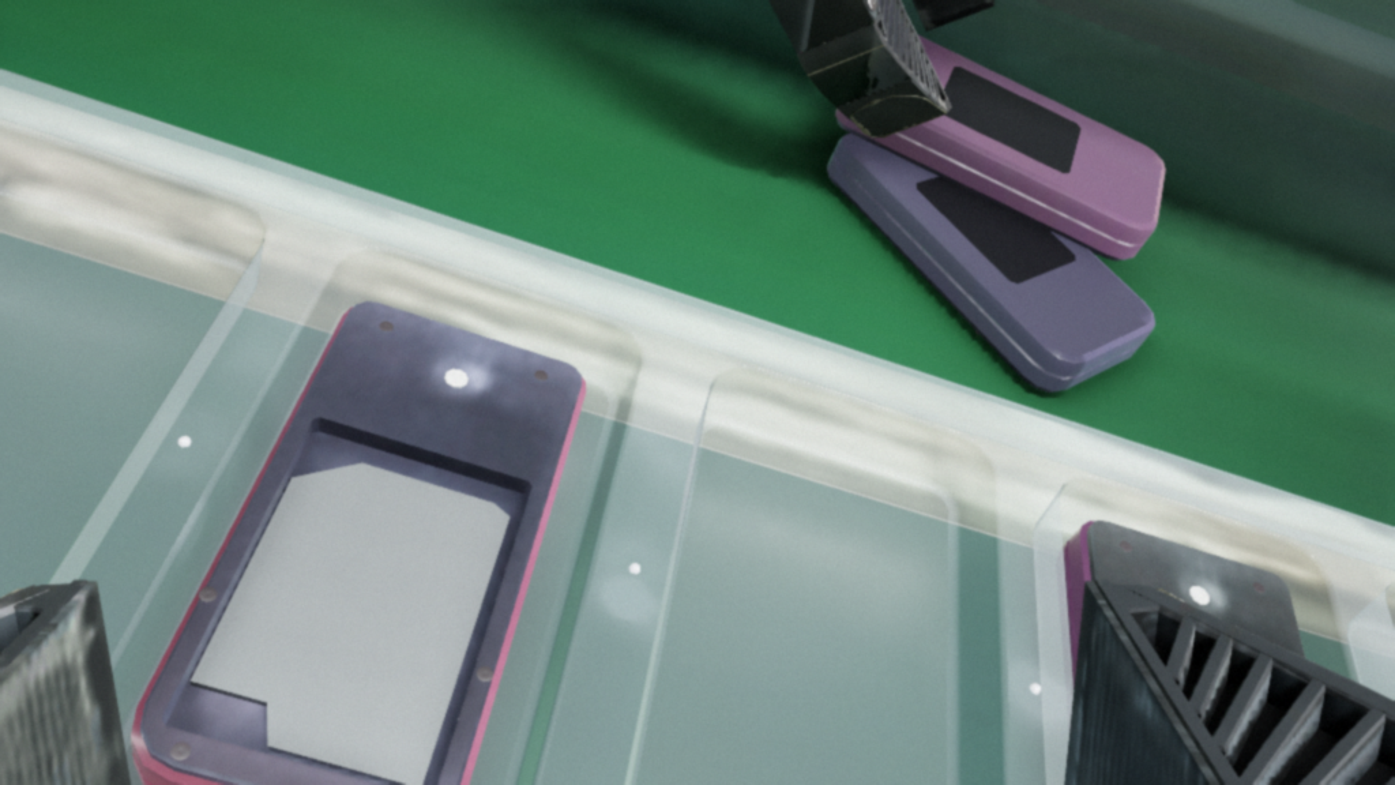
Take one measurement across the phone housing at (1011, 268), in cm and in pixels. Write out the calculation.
True span ≈ 9.6 cm
Endpoints: (899, 156), (1110, 367)
Apparent span = √((1110 - 899)² + (367 - 156)²) = 298 px
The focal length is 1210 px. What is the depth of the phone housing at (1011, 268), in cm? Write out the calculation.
Depth = focal length · true span / apparent span = 1210 · 9.6 / 298 = 39.0 cm
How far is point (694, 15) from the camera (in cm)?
45.1
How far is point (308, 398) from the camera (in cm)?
23.8
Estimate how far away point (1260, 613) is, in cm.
27.5
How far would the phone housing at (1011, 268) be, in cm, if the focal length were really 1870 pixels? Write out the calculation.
Depth = focal length · true span / apparent span = 1870 · 9.6 / 298 = 60.2 cm
